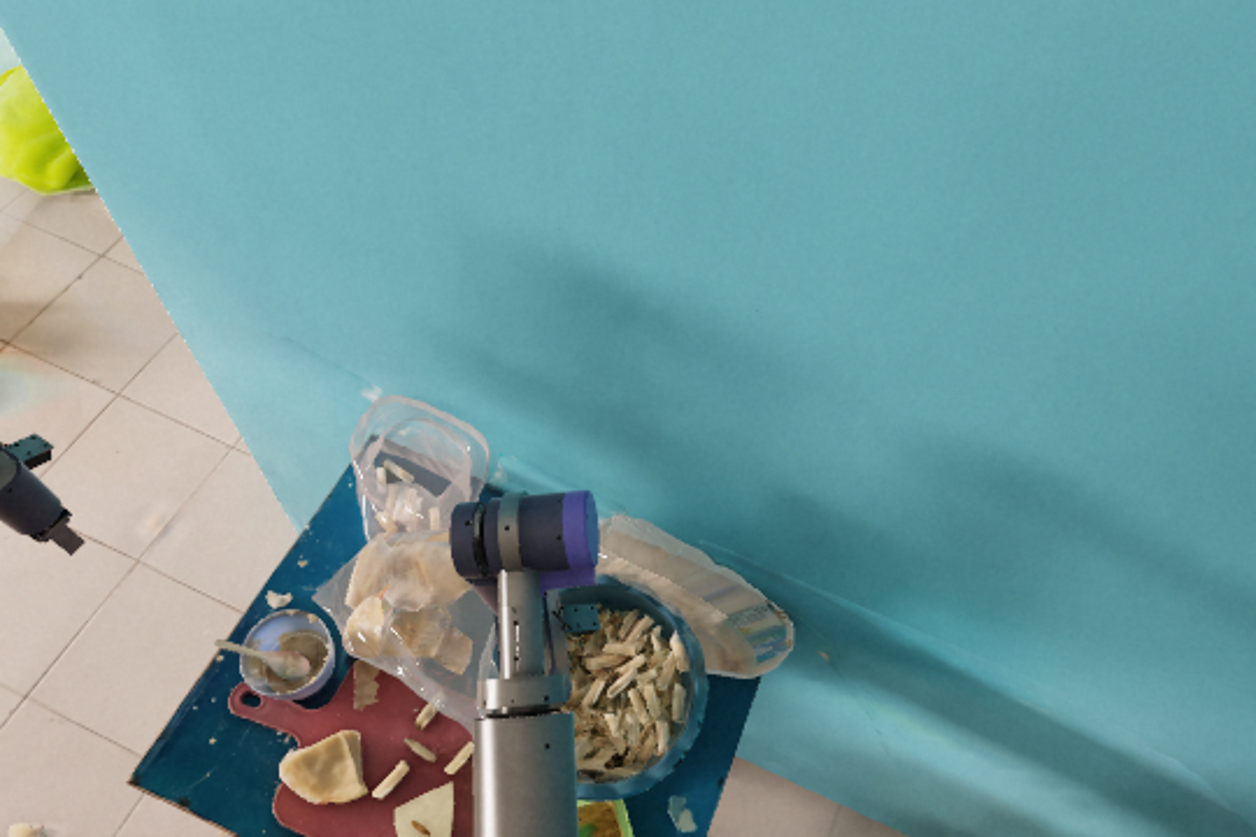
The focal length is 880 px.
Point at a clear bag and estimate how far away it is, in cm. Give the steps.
Pixel: (405, 433)
Opposite edges: (353, 472), (490, 455)
Size in pixels = √((490 - 353)² + (472 - 455)²) = 138 px
Physical size ≈ 15.7 cm
Depth = focal length × physical size / size in pixels = 880 × 15.7 / 138 = 100.1 cm
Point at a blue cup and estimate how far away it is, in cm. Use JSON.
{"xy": [296, 624], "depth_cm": 102.1}
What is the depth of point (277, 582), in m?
1.08
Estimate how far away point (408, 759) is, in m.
0.99
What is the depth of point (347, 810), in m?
0.95
